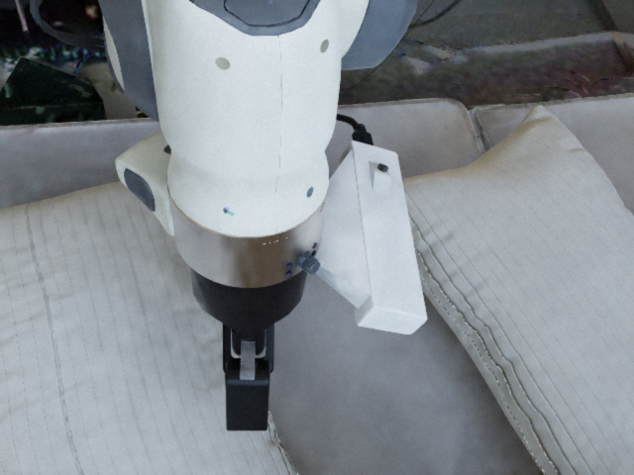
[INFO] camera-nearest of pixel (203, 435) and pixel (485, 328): pixel (203, 435)
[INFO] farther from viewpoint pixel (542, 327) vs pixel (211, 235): pixel (542, 327)
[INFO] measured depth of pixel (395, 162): 468 mm
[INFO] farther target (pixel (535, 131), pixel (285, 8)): pixel (535, 131)
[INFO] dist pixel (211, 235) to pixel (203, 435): 261 mm
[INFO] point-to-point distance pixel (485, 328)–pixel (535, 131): 252 mm
